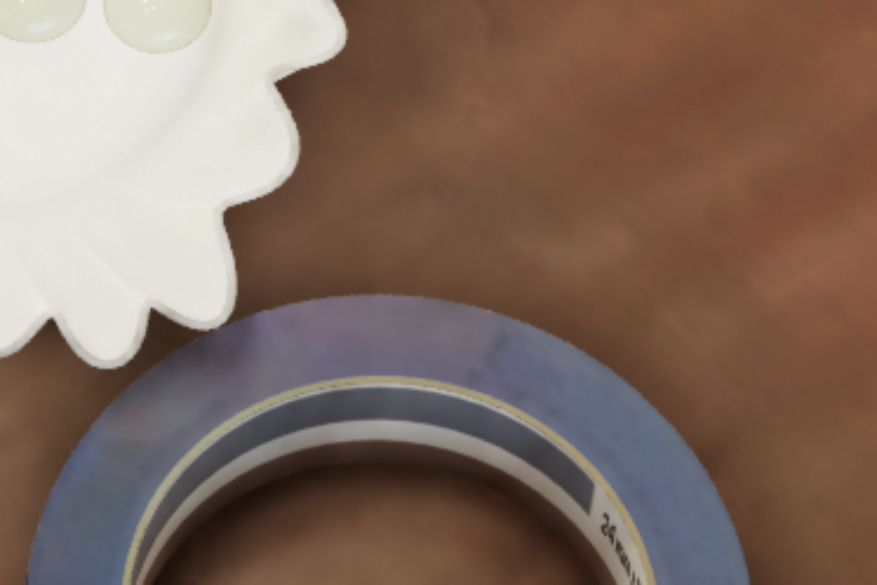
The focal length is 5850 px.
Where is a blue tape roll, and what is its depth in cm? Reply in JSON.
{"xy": [525, 377], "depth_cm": 89.5}
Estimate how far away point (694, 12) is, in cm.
96.4
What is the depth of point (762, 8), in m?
0.96
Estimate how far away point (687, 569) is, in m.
0.88
